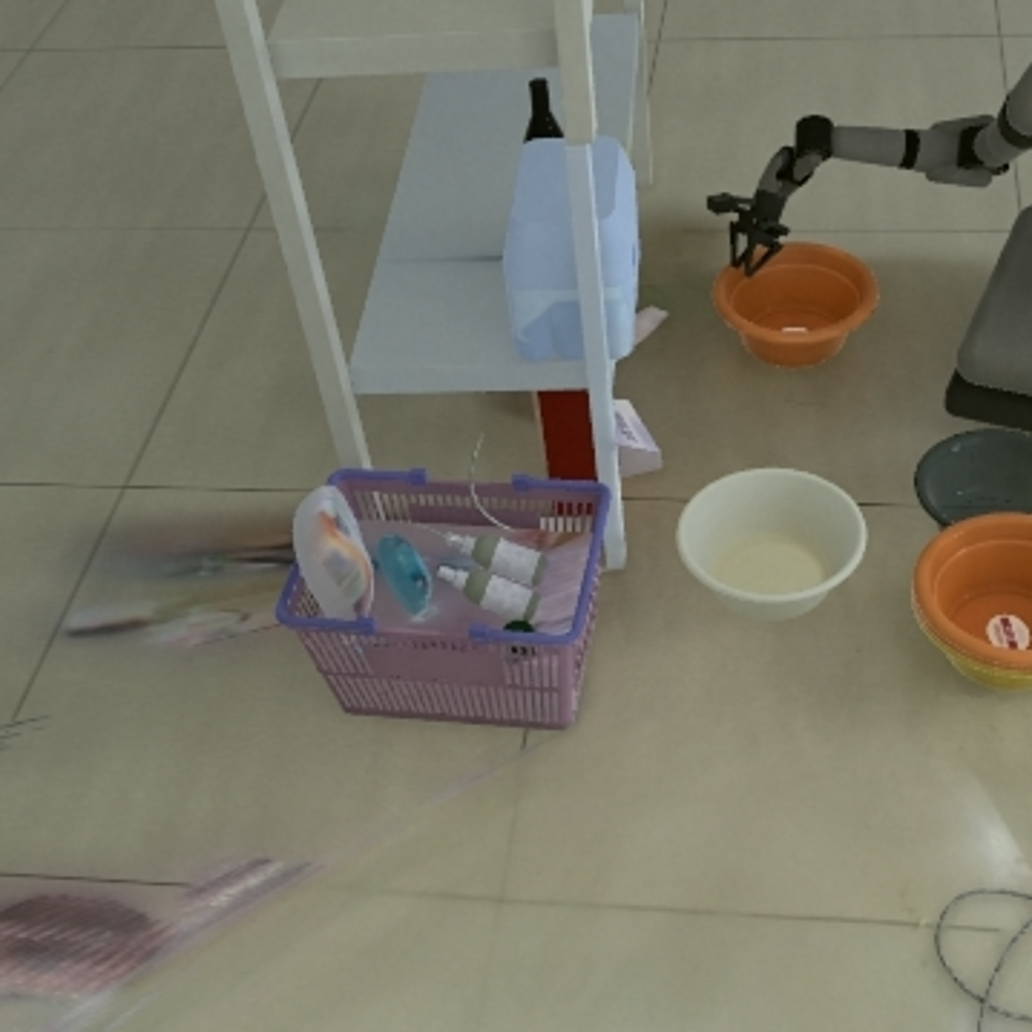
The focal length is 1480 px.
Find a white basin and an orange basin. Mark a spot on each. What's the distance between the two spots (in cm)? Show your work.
White basin: at (725, 538), depth ≈ 241.6 cm
Orange basin: at (797, 311), depth ≈ 283.6 cm
Gap across the image ≈ 49.8 cm
Depth gap = 283.6 - 241.6 = 42.0 cm
Distance = sqrt(gap across the image^2 + depth gap^2) = sqrt(49.8^2 + 42.0^2) = 65.1 cm
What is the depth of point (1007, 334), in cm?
243.4
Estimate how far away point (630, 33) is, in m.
2.834
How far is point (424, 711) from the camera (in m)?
2.235
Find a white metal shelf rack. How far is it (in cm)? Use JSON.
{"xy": [536, 15], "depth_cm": 181.6}
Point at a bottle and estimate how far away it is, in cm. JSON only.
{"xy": [504, 564], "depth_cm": 216.5}
